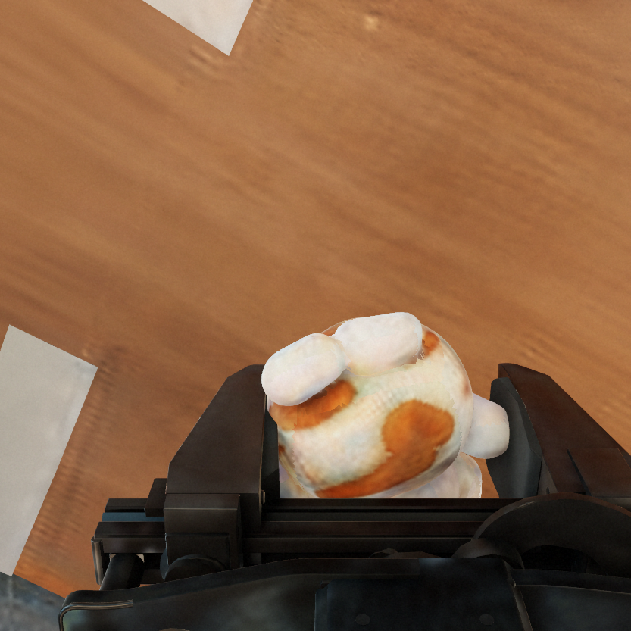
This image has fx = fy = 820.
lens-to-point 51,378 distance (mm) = 266
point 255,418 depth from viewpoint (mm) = 153
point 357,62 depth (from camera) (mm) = 225
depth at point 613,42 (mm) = 221
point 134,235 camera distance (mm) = 246
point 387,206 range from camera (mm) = 241
